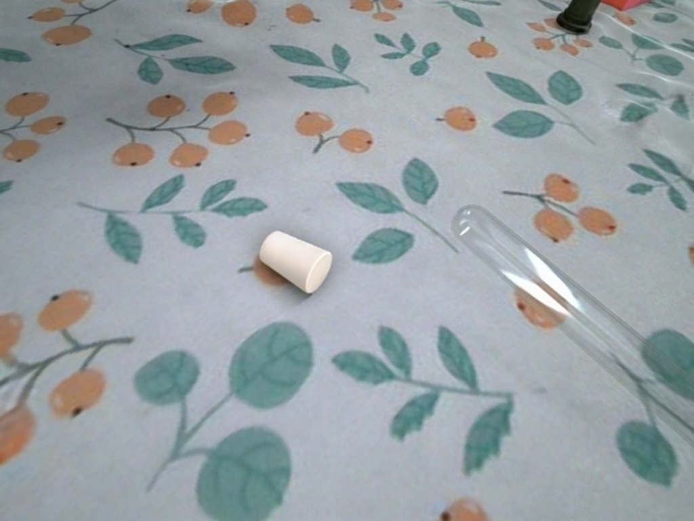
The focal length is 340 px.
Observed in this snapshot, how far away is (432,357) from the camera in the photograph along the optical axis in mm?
143

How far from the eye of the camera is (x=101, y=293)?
0.476ft

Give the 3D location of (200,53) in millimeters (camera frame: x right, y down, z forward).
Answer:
(-105, -148, 240)

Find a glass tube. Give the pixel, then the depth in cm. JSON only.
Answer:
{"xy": [589, 326], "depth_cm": 13.8}

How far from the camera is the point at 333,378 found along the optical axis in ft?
0.445

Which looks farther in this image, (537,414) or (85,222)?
(85,222)

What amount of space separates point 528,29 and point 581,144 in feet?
0.500

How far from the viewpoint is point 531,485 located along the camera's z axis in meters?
0.121

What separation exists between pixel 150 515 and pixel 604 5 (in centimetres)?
53.1

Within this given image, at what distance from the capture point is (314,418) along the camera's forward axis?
127 mm

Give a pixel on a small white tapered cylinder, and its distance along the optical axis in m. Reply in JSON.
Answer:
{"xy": [291, 260], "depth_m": 0.141}

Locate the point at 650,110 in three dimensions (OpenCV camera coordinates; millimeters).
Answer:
(227, -112, 251)

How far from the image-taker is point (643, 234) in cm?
18.8

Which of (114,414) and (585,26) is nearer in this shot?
(114,414)

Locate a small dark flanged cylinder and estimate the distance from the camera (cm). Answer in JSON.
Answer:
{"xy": [578, 9], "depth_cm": 30.2}

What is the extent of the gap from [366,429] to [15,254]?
17.2 cm

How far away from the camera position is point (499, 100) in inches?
9.61

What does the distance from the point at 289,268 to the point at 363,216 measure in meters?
0.057

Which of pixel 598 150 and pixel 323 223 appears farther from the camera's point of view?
pixel 598 150

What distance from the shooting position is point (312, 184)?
0.188 metres
